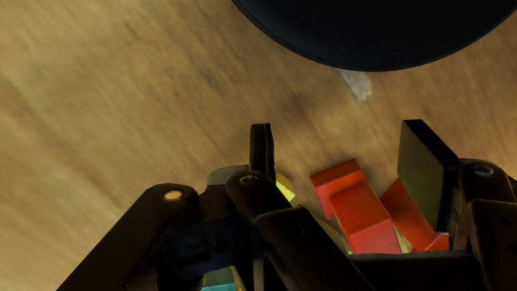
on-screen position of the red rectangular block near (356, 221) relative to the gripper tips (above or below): below
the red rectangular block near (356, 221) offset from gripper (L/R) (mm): right by 30
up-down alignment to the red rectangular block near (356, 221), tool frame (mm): down by 85
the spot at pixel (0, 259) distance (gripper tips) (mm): 243
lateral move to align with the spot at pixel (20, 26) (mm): left by 145
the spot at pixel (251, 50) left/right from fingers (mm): left by 27
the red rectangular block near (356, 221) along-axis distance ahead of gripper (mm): 78
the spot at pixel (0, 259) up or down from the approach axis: down
